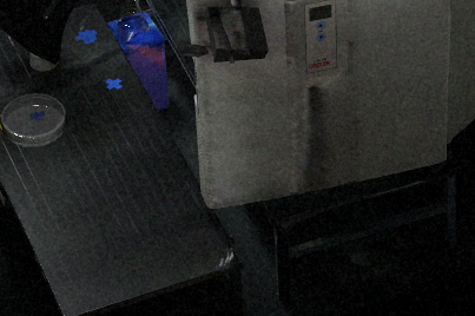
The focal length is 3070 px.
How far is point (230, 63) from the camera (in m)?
3.87
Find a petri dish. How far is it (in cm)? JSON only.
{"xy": [50, 117], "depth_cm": 432.1}
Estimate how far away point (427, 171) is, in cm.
421.6
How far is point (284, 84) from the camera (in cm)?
401.2
